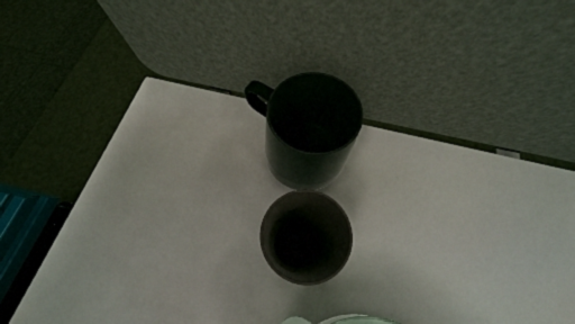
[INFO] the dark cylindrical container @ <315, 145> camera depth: 39.0 centimeters
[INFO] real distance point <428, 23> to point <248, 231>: 31.4 centimeters
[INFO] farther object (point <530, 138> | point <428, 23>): point <530, 138>
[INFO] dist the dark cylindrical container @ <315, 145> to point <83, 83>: 123.9 centimeters
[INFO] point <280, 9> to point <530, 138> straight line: 39.1 centimeters
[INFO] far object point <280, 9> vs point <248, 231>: point <248, 231>
